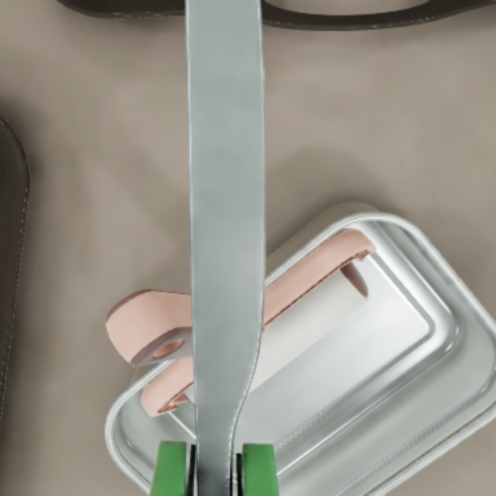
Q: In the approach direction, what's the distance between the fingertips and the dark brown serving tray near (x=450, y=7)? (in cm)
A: approx. 16.8 centimeters
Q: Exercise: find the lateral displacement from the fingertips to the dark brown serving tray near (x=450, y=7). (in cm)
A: 10.0 centimeters right
